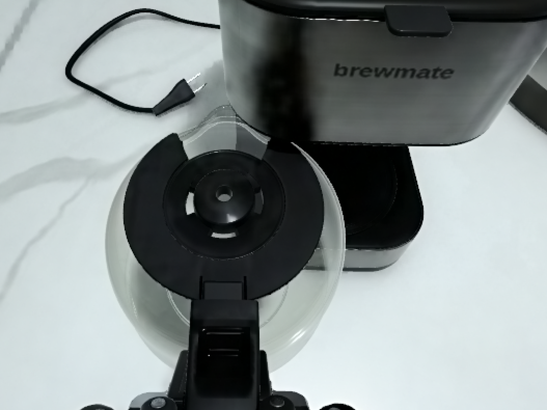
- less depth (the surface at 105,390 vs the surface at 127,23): surface at 105,390
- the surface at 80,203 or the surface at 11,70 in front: surface at 80,203
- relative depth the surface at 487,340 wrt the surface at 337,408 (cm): 18.9
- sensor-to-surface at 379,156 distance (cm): 36.0
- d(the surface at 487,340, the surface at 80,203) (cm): 33.1
